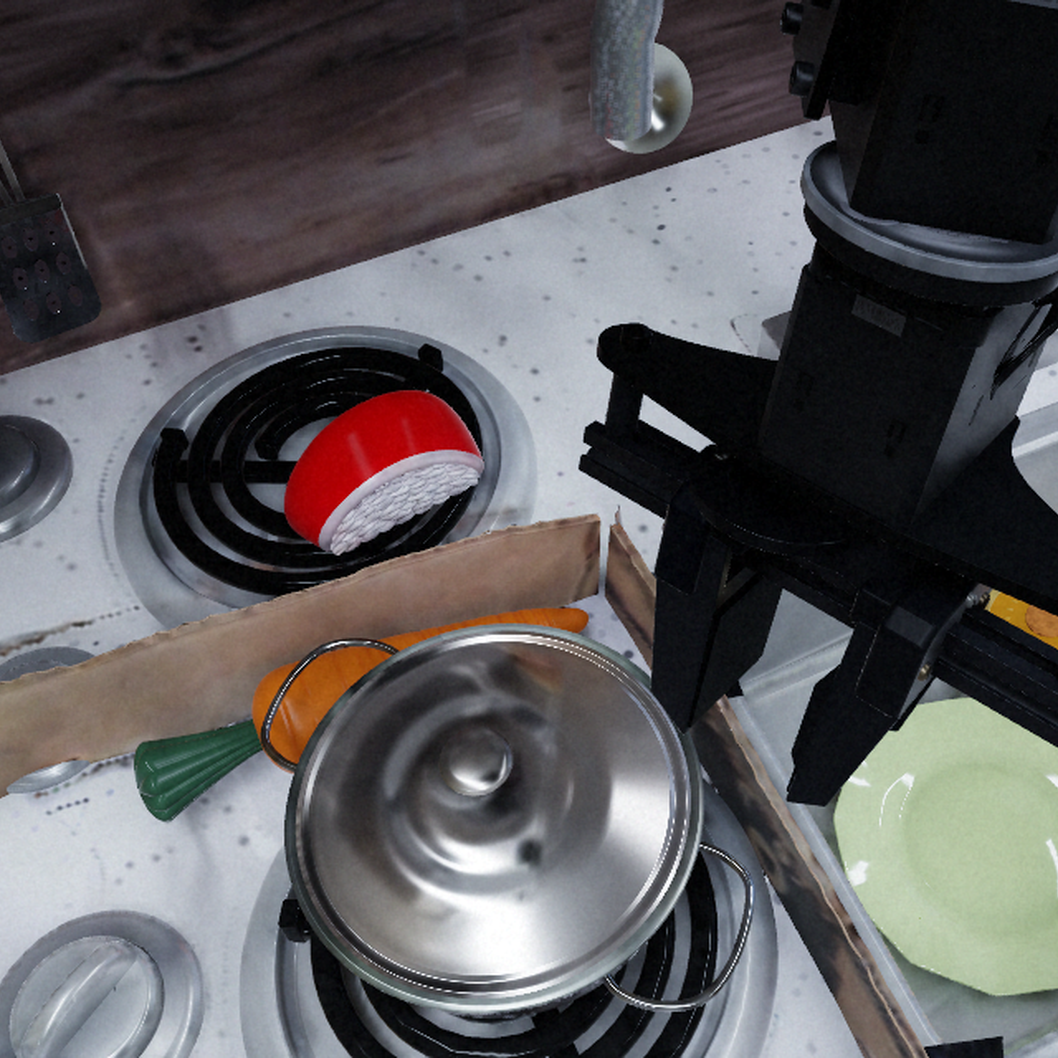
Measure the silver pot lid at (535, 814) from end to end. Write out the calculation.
Real span ≈ 8.7 cm
Endpoints: (295, 814), (688, 814)
Apparent span = 688 − 295 = 393 px
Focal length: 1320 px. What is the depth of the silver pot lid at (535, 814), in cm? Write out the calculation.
Depth = focal length × real span / apparent span = 1320 × 8.7 / 393 = 29.2 cm
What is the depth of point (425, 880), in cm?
27.8
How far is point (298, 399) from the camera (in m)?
0.418
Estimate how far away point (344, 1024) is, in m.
0.298
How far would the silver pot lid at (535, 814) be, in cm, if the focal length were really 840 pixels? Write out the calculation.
Depth = focal length × real span / apparent span = 840 × 8.7 / 393 = 18.6 cm
